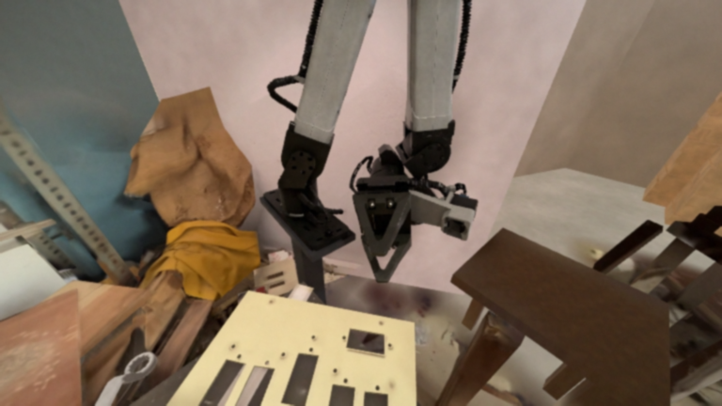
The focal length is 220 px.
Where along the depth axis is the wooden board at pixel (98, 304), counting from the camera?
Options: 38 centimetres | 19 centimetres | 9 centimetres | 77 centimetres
38 centimetres
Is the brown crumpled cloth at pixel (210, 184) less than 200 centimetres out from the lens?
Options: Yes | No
Yes
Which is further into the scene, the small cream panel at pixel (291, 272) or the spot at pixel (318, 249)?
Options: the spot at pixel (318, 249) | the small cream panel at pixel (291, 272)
the small cream panel at pixel (291, 272)
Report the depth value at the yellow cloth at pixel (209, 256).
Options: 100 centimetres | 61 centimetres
61 centimetres
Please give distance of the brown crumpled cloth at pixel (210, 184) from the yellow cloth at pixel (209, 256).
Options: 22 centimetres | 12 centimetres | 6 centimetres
22 centimetres
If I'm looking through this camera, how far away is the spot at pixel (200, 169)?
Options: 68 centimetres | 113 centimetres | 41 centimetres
68 centimetres
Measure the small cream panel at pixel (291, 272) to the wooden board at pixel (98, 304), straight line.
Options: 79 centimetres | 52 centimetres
52 centimetres
